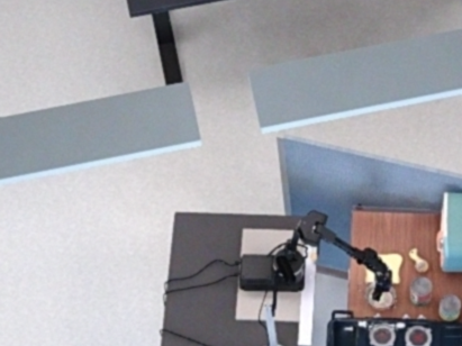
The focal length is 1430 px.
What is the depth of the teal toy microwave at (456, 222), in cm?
456.5
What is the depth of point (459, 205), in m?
4.53
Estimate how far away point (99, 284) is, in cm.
537.8
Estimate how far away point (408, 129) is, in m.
5.66
